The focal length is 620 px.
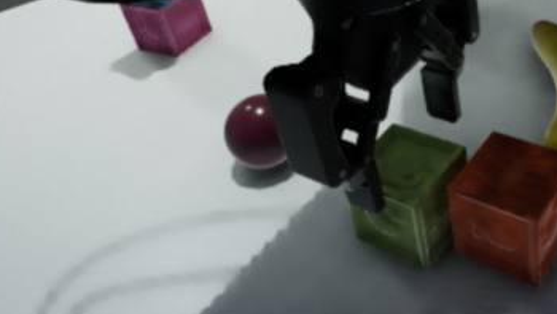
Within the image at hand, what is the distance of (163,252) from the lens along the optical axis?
1.403 feet

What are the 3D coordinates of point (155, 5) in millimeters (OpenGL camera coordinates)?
(-111, 141, -595)

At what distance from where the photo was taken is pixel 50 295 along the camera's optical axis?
426 millimetres

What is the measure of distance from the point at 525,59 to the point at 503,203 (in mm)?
221

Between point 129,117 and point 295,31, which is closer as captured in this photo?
point 129,117

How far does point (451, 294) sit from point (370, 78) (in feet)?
0.443

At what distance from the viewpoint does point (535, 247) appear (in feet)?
1.003

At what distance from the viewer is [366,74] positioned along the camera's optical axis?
0.286m

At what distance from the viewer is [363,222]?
376 mm

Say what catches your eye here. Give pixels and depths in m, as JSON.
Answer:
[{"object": "orange building block", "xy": [530, 204], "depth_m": 0.305}]

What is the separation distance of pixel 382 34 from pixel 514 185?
0.110m

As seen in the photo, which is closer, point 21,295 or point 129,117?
point 21,295

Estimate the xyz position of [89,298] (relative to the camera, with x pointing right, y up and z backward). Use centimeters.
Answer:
(-11.2, -8.5, -41.5)

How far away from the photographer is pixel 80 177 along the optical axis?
20.25 inches

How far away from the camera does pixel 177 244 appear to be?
0.430m

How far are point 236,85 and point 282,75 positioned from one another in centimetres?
29.8

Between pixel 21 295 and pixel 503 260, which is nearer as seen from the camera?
pixel 503 260

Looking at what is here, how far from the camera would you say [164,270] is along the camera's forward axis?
0.415 m
